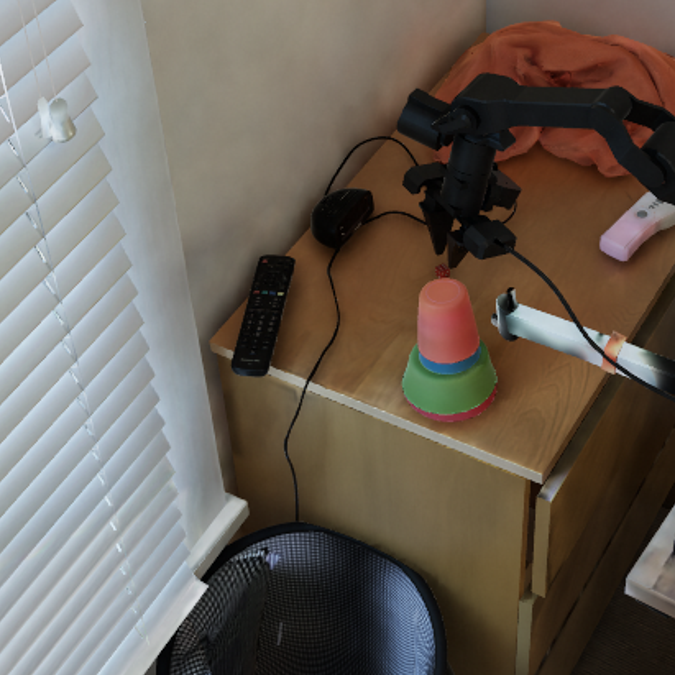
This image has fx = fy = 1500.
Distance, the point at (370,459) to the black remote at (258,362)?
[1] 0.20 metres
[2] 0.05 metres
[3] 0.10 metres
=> 1
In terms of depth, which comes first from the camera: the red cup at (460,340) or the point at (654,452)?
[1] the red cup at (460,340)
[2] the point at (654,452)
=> 1
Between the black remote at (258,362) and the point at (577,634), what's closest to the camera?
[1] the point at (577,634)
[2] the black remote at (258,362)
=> 2
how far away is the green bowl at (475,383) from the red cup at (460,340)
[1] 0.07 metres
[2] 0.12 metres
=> 1
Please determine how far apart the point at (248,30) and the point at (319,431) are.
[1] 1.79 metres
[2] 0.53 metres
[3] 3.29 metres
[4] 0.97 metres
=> 2
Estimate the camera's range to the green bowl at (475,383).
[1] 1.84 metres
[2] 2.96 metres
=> 1
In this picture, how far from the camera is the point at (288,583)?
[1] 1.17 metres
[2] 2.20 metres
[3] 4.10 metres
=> 2
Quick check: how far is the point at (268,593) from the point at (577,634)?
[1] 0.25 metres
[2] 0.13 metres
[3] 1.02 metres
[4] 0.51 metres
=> 4
